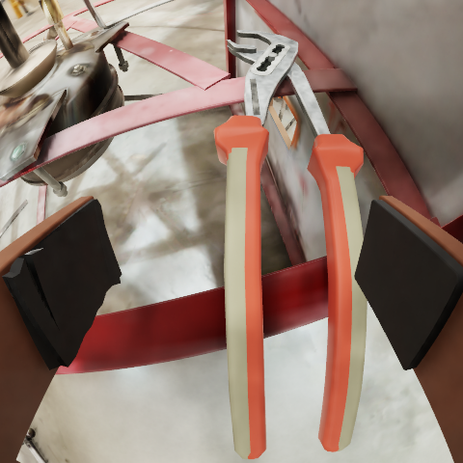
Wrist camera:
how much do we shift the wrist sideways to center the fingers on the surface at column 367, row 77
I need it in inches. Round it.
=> right by 4
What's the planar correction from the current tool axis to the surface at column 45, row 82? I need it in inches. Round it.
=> left by 7 and up by 3
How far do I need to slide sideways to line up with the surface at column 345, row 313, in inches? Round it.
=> right by 2
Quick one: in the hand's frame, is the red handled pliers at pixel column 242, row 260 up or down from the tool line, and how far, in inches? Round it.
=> down by 1
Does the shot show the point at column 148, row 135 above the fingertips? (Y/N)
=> Y
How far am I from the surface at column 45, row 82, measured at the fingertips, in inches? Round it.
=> 10
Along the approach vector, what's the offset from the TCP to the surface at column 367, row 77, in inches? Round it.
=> 6
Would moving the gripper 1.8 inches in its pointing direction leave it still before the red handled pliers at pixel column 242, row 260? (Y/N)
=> N
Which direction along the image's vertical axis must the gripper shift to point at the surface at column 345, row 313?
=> down
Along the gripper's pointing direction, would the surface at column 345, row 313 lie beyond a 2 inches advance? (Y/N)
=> N
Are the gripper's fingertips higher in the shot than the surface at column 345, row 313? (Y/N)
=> Y
